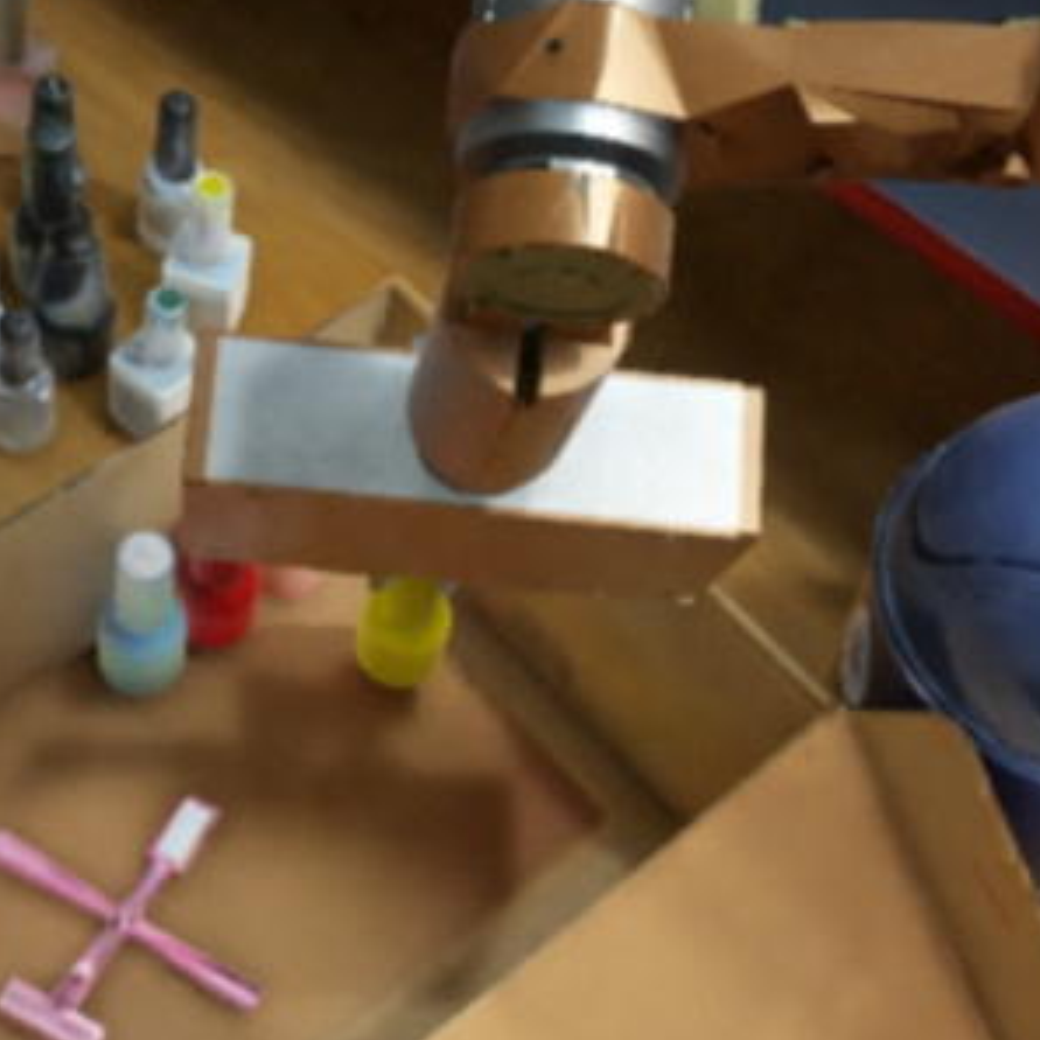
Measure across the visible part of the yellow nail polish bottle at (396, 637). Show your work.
Real size: about 3.1 cm
Edges: (357, 635), (444, 640)
Apparent size = sqrt((444 - 357)^2 + (640 - 635)^2) = 87 px
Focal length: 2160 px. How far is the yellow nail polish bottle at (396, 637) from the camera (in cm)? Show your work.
Depth = focal length * real size / apparent size = 2160 * 3.1 / 87 = 77.0 cm
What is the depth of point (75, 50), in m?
0.960
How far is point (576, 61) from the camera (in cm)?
43.7
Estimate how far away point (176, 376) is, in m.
0.820
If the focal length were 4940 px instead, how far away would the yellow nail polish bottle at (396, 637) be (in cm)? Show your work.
Depth = focal length * real size / apparent size = 4940 * 3.1 / 87 = 176.0 cm
